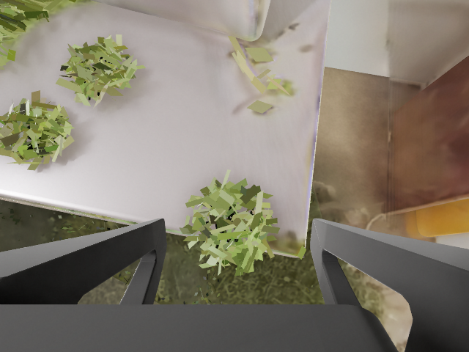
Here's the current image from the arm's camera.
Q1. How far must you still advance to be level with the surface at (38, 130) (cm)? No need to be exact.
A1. 6

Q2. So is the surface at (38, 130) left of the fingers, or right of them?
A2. left

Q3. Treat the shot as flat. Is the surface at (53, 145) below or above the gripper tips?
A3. above

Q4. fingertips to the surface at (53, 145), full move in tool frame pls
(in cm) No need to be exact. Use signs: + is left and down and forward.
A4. (+11, -2, +6)

